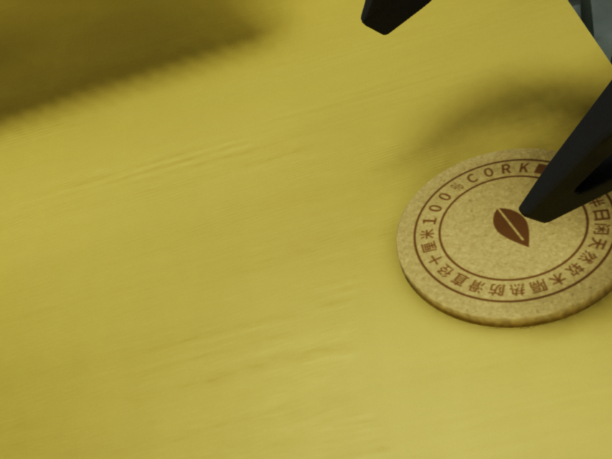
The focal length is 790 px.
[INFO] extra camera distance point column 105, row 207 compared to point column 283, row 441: 13.8 cm
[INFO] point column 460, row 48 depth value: 44.9 cm
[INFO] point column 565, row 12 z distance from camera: 44.4 cm
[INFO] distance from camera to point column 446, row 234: 34.3 cm
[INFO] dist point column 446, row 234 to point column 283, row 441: 11.3 cm
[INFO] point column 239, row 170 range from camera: 42.8 cm
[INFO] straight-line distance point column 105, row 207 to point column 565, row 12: 28.1 cm
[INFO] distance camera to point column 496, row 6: 46.7 cm
